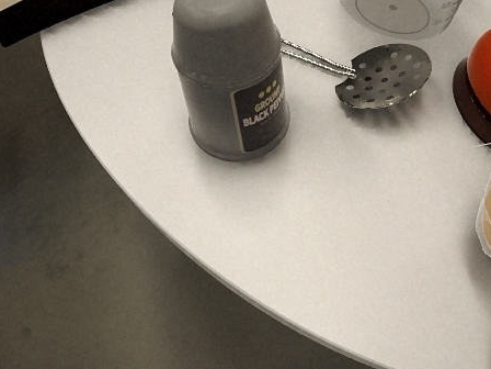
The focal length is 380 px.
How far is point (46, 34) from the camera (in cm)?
20.6
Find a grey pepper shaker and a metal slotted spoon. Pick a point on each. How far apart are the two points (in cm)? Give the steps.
Grey pepper shaker: pixel (231, 119), depth ≈ 13.3 cm
Metal slotted spoon: pixel (385, 51), depth ≈ 17.8 cm
Difference in the image plane ≈ 8.3 cm
Depth difference = 17.8 - 13.3 = 4.5 cm
Total distance = sqrt(difference in the image plane^2 + depth difference^2) = sqrt(8.3^2 + 4.5^2) = 9.4 cm
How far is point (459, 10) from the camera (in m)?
0.206
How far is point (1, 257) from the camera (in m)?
0.871
